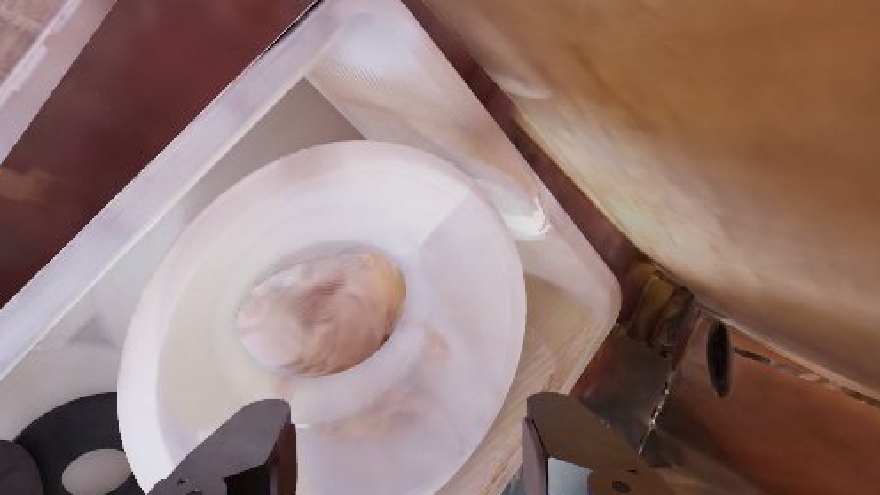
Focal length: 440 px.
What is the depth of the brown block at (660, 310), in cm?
98.7
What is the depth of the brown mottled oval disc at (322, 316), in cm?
45.8
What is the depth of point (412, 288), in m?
0.504
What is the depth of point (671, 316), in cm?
95.6
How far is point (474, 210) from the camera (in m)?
0.405
